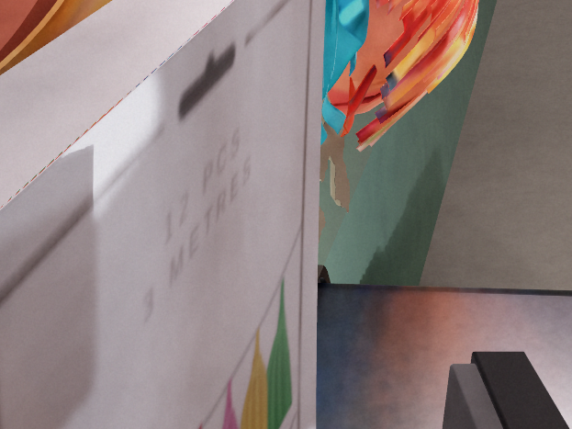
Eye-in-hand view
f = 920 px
<question>If you stretched a string from the point at (x=290, y=169) straight to the point at (x=242, y=324), how long would it be? Measure in cm. Just the number.</question>
<answer>3.7</answer>
<question>farther from camera: the point at (x=241, y=202) or the point at (x=491, y=366)?</question>
<answer>point at (x=241, y=202)</answer>
<question>Say whether the point at (x=242, y=324) sits closer to the lens than the point at (x=459, y=58) does. Write 1 for yes and 0 for no.</question>
<answer>1</answer>
<question>please estimate depth for the point at (x=373, y=366)
Measure in cm. Just the number.</question>
<answer>53.4</answer>
<question>Who's farther from the camera here, the point at (x=345, y=355) or the point at (x=290, y=169)?</question>
<answer>point at (x=345, y=355)</answer>
